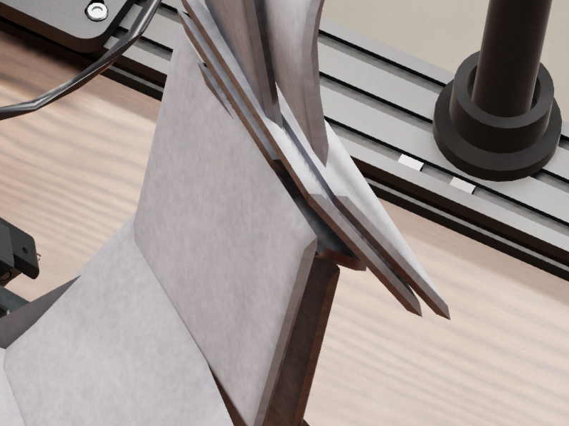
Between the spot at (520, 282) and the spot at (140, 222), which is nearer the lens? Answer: spot at (140, 222)
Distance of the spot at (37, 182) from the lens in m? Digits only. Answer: 1.5
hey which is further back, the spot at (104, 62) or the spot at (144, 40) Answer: spot at (144, 40)
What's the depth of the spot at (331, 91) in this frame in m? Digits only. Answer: 1.5
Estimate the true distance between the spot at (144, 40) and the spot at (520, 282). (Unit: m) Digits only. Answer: 0.2
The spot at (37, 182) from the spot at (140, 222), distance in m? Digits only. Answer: 0.5
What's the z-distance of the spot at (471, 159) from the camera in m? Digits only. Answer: 1.5
